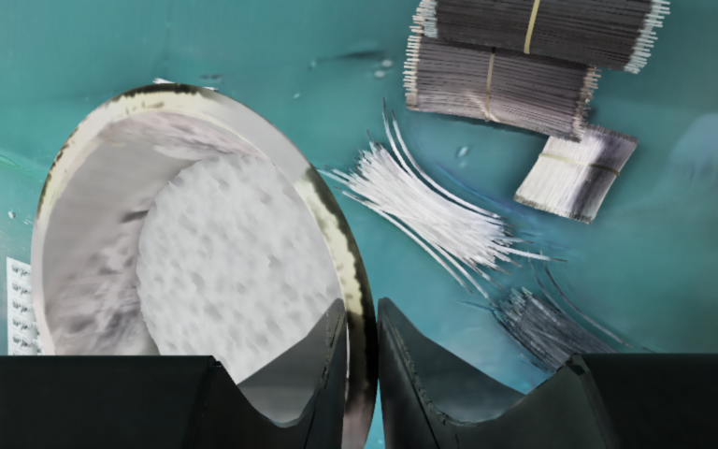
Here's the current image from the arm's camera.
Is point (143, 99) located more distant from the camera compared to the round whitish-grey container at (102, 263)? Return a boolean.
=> False
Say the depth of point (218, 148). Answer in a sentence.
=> From the lens, point (218, 148) is about 6.5 inches away.
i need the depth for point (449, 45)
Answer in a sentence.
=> The camera sees point (449, 45) at a depth of 9.2 inches.
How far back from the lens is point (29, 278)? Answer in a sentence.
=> Looking through the camera, point (29, 278) is about 17.2 inches away.
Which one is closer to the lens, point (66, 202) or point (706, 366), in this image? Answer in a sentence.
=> Comparing point (66, 202) and point (706, 366), the smaller distance from the camera belongs to point (706, 366).
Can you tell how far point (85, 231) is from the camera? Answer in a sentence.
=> Point (85, 231) sits 7.1 inches from the camera.
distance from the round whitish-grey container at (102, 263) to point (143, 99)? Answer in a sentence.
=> The distance from the round whitish-grey container at (102, 263) to point (143, 99) is 3.0 inches.
